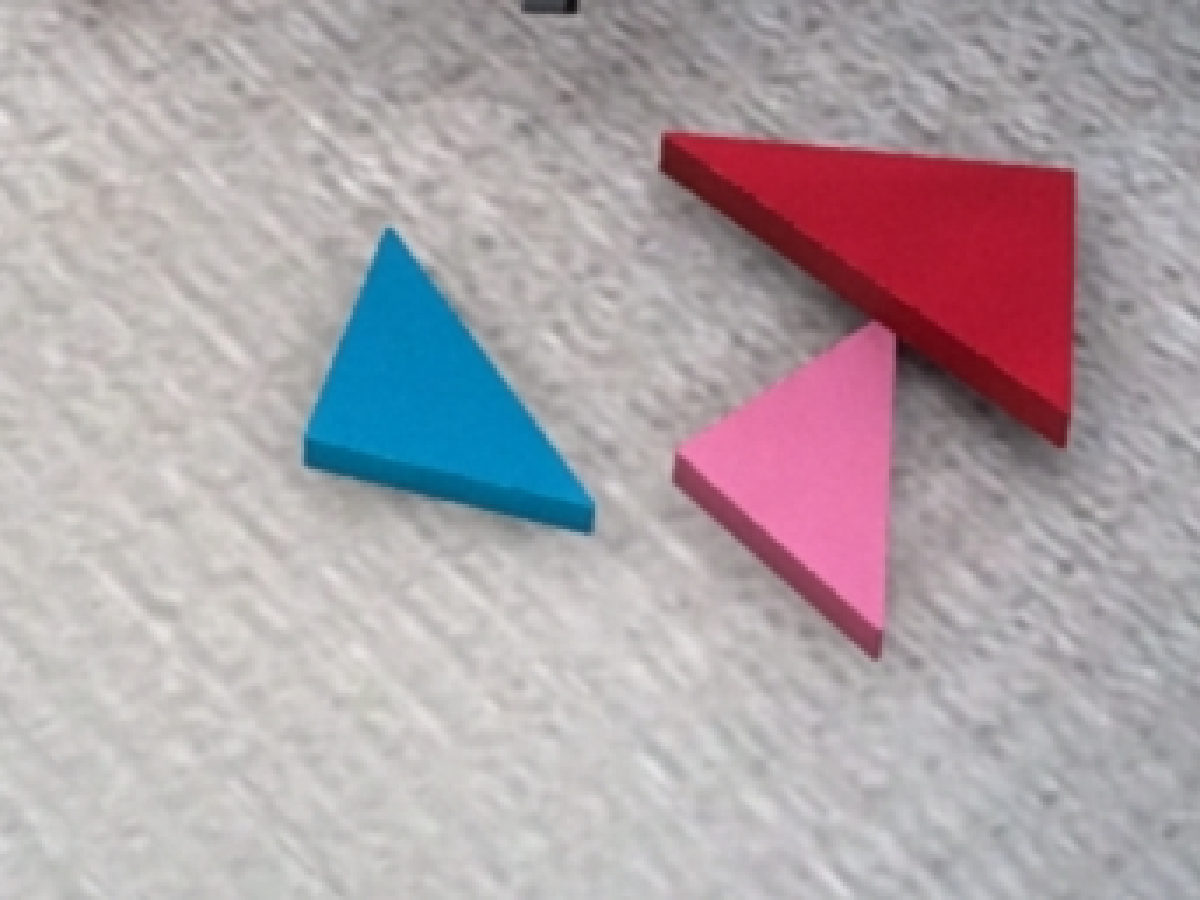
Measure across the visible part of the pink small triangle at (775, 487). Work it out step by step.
Physical size ≈ 2.5 cm
Edge pixels: (675, 484), (887, 492)
Apparent size = √((887 − 675)² + (492 − 484)²) = 212 px
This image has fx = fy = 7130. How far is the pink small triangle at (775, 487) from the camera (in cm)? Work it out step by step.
Depth = focal length × physical size / apparent size = 7130 × 2.5 / 212 = 84.1 cm
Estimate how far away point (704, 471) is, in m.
0.83
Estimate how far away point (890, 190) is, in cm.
86.2
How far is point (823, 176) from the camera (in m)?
0.86
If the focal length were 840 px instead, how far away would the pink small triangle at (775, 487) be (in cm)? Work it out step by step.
Depth = focal length × physical size / apparent size = 840 × 2.5 / 212 = 9.9 cm
